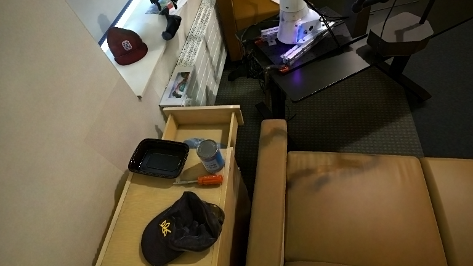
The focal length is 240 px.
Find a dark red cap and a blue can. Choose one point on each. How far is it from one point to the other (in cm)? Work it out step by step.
Dark red cap: at (119, 37), depth ≈ 126.8 cm
Blue can: at (207, 153), depth ≈ 80.6 cm
Difference across the image ≈ 76.7 cm
Depth difference = 126.8 − 80.6 = 46.2 cm
Distance = √(difference across the image² + depth difference²) = √(76.7² + 46.2²) = 89.5 cm
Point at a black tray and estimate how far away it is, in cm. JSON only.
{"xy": [165, 162], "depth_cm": 94.1}
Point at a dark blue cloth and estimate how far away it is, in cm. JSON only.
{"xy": [167, 33], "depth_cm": 133.3}
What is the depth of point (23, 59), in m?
0.647
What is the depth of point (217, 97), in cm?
212.4
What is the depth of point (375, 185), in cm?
102.9
